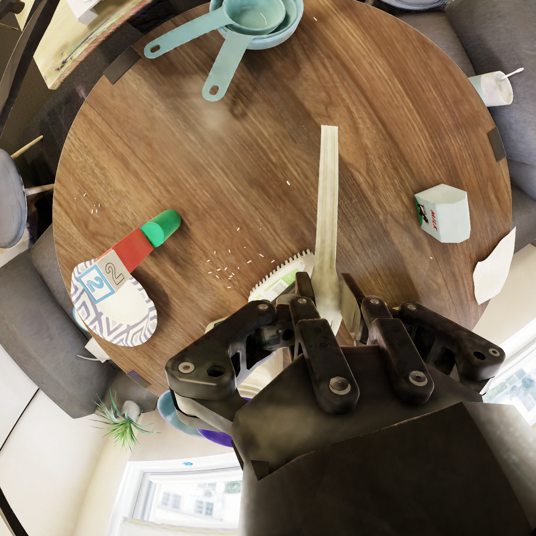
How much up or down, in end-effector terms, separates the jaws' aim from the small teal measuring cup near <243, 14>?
Up: 0.258 m
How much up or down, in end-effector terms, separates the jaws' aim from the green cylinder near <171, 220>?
Up: 0.020 m
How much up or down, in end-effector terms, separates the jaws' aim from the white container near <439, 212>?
Up: 0.040 m
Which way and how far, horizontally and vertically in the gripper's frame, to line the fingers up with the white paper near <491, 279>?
Right: 0.357 m and down: 0.073 m
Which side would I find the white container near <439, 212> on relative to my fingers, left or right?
Right
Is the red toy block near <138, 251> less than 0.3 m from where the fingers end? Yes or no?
Yes
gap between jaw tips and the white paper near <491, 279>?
0.406 m
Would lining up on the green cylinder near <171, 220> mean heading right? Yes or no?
No
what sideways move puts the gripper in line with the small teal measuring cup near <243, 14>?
Left: 0.064 m
